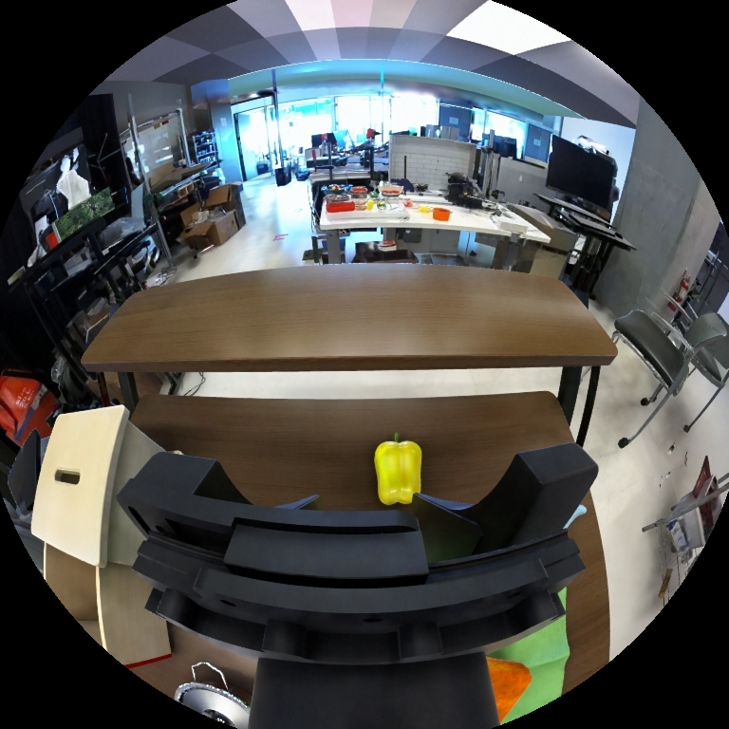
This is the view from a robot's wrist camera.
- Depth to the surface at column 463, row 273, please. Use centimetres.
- ~27.3 centimeters.
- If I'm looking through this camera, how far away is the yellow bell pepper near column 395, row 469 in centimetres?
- ~21.9 centimeters.
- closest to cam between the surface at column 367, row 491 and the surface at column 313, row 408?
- The surface at column 367, row 491.
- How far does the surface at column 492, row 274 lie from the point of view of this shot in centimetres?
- ~27.5 centimeters.
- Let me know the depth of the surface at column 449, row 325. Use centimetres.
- ~21.0 centimeters.
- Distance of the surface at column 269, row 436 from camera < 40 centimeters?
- Yes.
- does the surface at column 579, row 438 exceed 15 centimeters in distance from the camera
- Yes.
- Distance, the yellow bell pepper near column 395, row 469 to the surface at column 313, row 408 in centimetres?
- ~13.1 centimeters.
